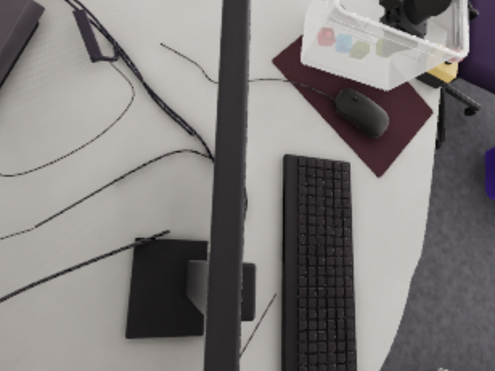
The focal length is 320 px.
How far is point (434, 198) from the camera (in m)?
1.69
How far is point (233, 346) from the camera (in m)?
0.20
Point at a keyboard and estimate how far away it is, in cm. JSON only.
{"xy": [320, 190], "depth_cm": 63.5}
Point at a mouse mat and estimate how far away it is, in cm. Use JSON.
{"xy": [378, 161], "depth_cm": 71.1}
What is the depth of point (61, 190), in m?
0.52
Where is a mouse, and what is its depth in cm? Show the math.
Pixel: (352, 100)
Opposite edges: (339, 94), (384, 129)
Size in the image = sqrt((384 - 339)^2 + (129 - 94)^2) = 57 px
True size ≈ 12.5 cm
Depth = focal length * true size / size in the image = 320 * 12.5 / 57 = 70.2 cm
